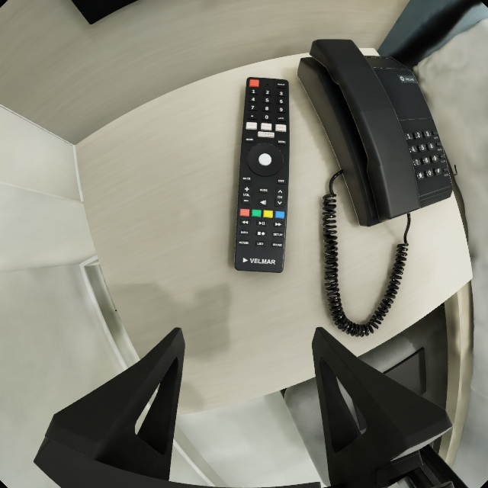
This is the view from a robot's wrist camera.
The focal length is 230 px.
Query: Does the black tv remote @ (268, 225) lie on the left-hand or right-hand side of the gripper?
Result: Looks like right.
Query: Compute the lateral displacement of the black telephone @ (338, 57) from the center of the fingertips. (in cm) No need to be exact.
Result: About 9 cm to the right.
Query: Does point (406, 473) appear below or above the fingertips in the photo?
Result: Point (406, 473) appears below the fingertips in the photo.
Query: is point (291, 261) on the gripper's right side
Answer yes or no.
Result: Yes
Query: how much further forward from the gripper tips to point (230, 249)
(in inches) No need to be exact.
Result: About 5 in, forward only.
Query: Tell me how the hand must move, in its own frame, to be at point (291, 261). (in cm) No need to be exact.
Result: Shift 4 cm to the right, 3 cm down and 12 cm forward.
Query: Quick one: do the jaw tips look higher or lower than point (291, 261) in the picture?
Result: The jaw tips are lower in the picture.
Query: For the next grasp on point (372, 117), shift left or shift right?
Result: For point (372, 117), it's right.
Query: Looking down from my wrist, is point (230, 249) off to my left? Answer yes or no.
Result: Yes
